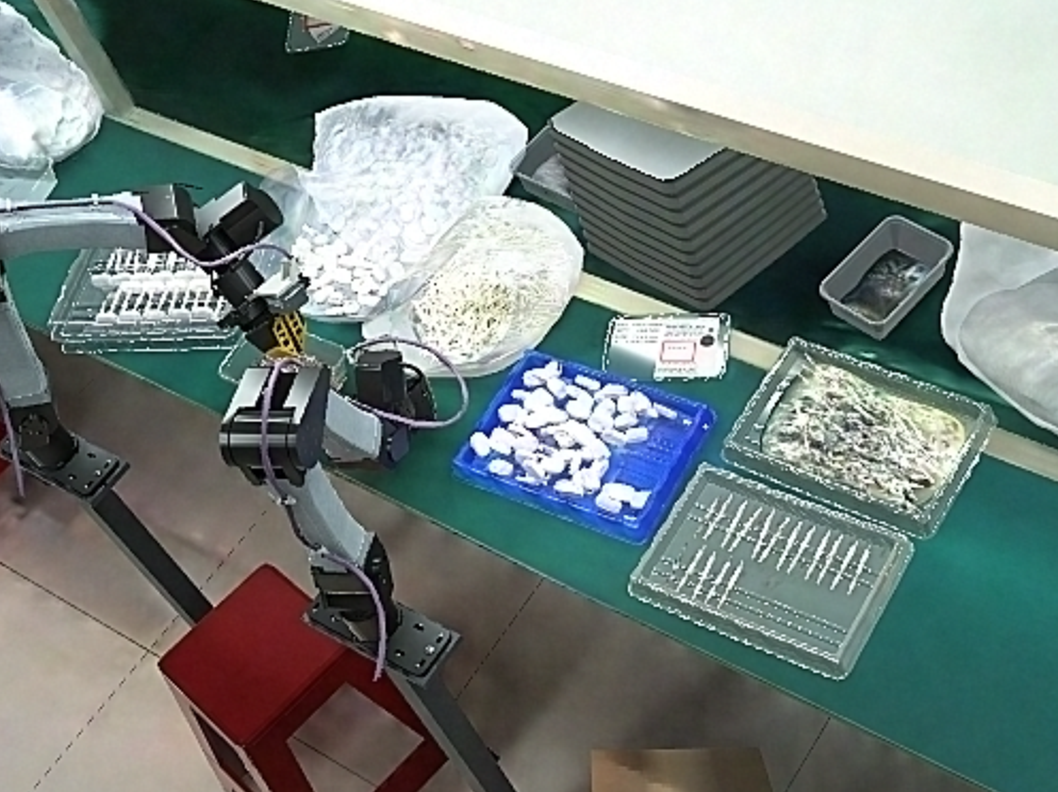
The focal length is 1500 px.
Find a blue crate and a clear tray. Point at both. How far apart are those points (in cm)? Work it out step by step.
Blue crate: at (660, 469), depth ~ 198.9 cm
Clear tray: at (788, 620), depth ~ 182.9 cm
Gap across the image ~ 24.1 cm
Depth gap = 198.9 - 182.9 = 16.0 cm
Distance = sqrt(gap across the image**2 + depth gap**2) = sqrt(24.1**2 + 16.0**2) = 28.9 cm
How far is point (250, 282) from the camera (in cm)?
198.0
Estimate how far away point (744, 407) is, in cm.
202.3
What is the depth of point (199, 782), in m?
2.71
